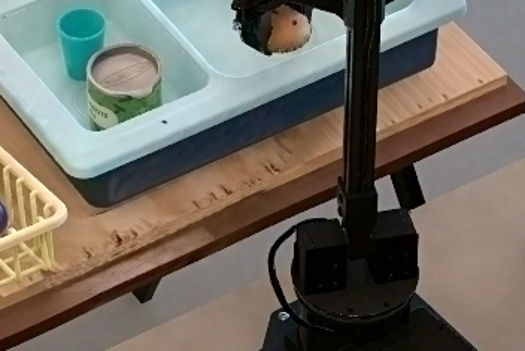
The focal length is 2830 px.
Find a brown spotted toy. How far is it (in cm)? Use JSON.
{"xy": [293, 23], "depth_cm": 237.6}
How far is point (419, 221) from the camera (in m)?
2.372
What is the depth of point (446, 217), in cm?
237.5
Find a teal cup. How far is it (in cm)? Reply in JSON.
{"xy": [88, 36], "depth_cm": 243.9}
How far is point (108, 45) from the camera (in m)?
2.468
